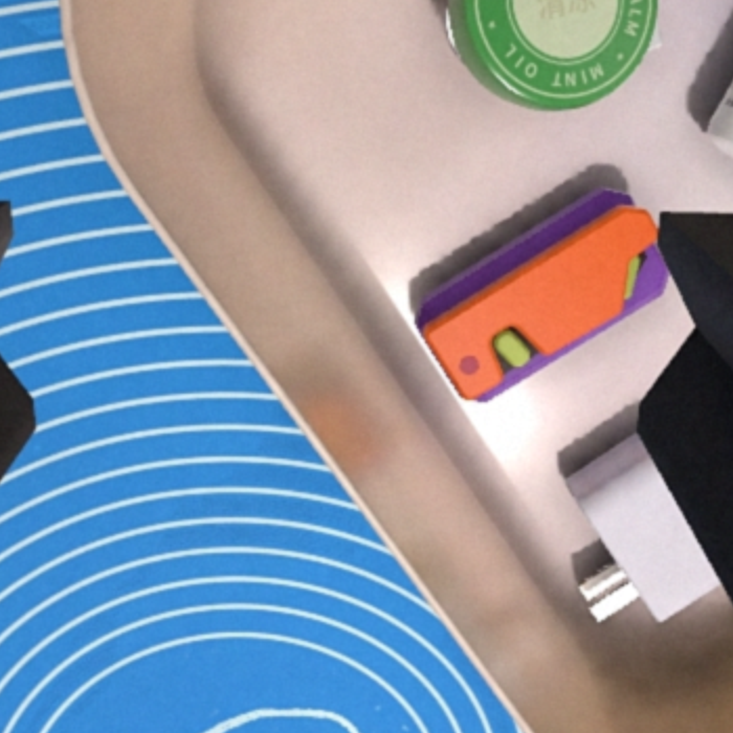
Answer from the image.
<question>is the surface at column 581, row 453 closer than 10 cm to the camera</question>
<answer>no</answer>
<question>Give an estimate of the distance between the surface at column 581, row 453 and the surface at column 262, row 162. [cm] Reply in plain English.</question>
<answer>That's roughly 12.3 cm.</answer>
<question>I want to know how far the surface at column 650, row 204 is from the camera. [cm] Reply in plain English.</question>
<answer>Roughly 29.9 cm.</answer>
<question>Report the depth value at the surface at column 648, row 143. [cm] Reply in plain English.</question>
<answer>29.5 cm or so.</answer>
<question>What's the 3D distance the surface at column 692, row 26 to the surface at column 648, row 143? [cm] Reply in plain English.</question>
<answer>About 3.2 cm.</answer>
